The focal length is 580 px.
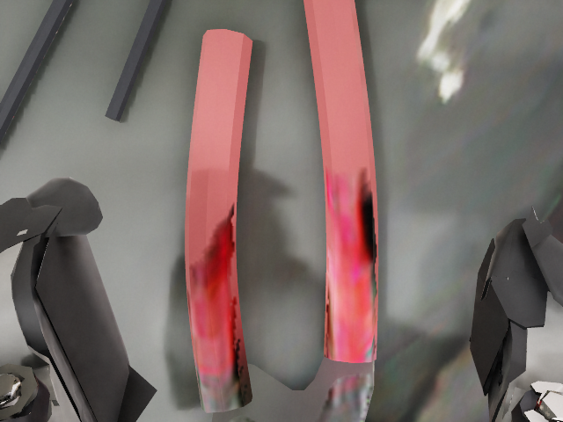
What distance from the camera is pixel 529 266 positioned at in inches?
4.31

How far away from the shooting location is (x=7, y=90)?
16.6 centimetres

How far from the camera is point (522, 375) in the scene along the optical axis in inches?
3.61

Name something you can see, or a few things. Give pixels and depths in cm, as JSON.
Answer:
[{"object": "red handled cutter", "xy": [357, 310], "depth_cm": 14.8}, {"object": "thin dark rod", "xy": [14, 90], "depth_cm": 16.5}]

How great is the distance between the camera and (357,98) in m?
0.15

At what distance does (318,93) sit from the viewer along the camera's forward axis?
15.7cm

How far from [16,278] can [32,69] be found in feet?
0.33

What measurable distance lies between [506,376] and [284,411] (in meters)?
0.07

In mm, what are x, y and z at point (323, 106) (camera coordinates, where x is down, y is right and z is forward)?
(-28, 11, 156)

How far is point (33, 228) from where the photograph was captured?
92mm

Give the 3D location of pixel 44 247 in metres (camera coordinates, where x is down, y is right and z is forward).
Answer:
(0.006, -0.038, 0.092)

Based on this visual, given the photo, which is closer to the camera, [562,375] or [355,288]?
[562,375]

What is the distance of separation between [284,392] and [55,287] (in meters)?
0.09

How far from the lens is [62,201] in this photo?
3.86 inches

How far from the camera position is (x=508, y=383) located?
0.300 ft

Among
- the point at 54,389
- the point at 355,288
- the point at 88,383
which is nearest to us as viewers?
the point at 54,389

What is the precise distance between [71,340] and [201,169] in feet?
0.21
